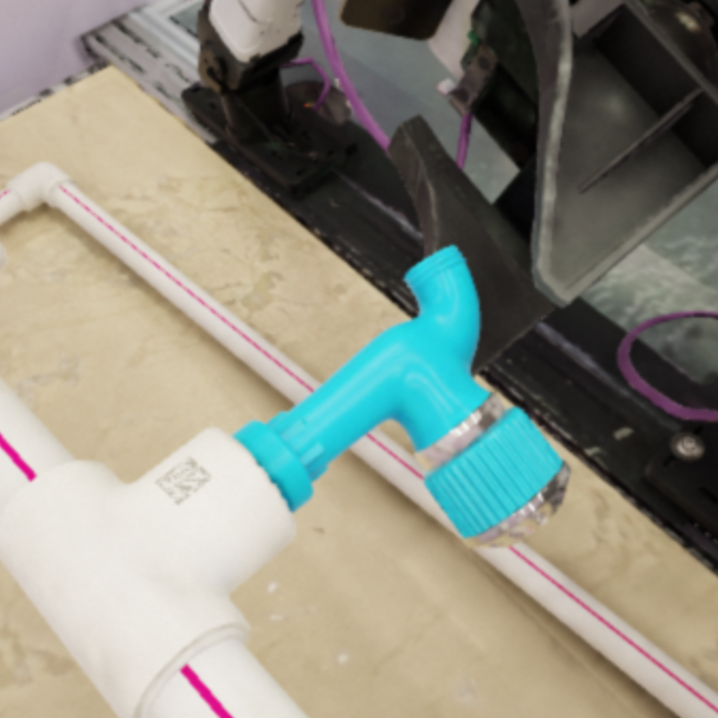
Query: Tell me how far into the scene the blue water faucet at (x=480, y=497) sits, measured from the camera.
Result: Maybe 23.8 cm.
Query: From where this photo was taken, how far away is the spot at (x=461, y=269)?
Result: Estimated at 26.1 cm.
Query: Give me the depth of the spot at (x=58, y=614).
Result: Depth: 20.1 cm.
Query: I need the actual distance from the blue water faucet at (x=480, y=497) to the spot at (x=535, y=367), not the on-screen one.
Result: Best guess: 46.0 cm.
